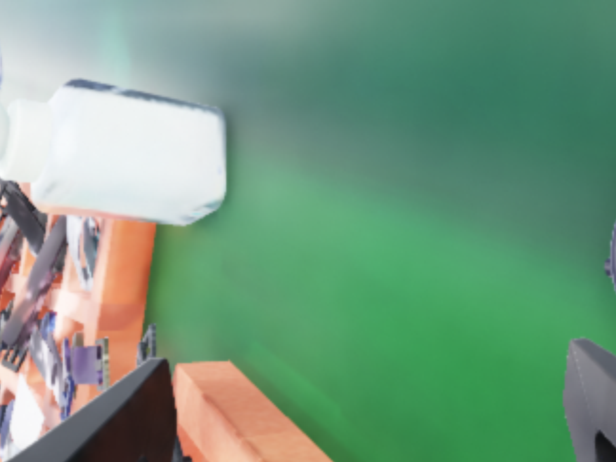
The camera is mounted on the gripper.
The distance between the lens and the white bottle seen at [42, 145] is 33.8 centimeters.
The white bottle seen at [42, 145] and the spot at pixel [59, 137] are 0.8 centimeters apart.
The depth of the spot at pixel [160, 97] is 36.9 centimeters.
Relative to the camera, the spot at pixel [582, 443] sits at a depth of 10.5 centimeters.
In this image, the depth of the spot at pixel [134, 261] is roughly 45.3 centimeters.
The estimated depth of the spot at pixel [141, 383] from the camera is 10.2 centimeters.
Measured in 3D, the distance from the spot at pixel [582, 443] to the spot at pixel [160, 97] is 31.1 centimeters.
